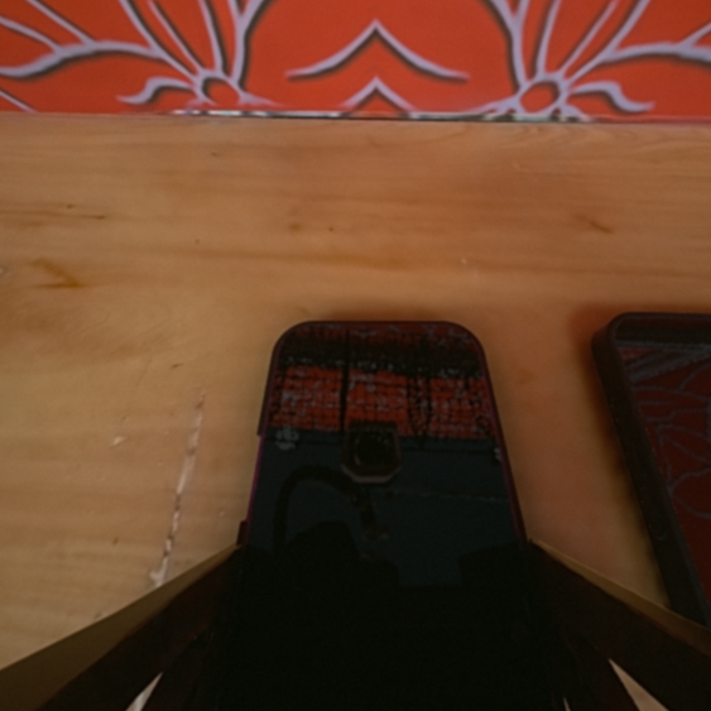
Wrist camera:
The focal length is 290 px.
The range from the camera to the black phone at (402, 596) is 72 millimetres.
The black phone at (402, 596) and the spot at (190, 107) are 320 millimetres apart.
The z-distance from the camera to the spot at (284, 77) is 186 millimetres.
The camera is separated from the spot at (186, 664) by 65 millimetres.
Relative to the camera, the spot at (135, 235) sits at a depth of 147 millimetres.
